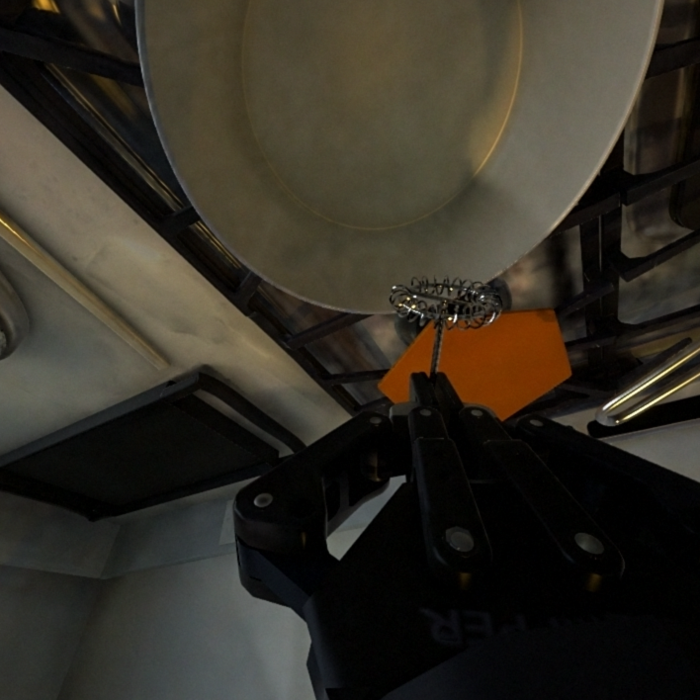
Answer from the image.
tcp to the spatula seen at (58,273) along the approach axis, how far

13.5 cm.

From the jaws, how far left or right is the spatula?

Left 28.8 cm.

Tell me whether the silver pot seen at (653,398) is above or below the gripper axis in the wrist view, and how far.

Down 1.3 cm.

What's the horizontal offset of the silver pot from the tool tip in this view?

Right 13.1 cm.

